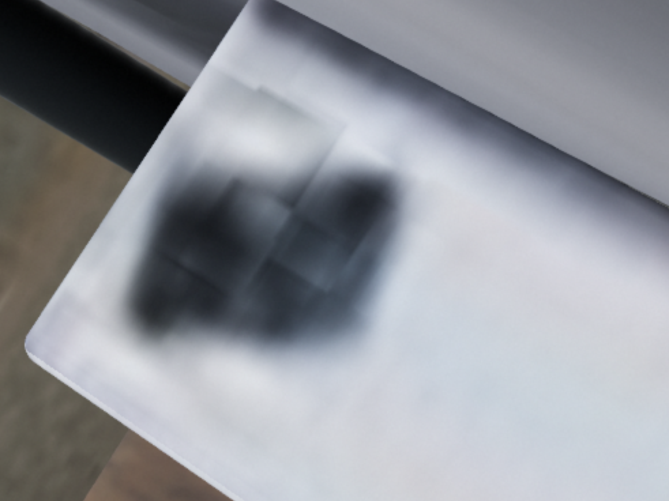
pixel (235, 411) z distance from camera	66 cm.
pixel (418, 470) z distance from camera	63 cm.
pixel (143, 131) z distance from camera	93 cm.
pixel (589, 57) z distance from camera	36 cm.
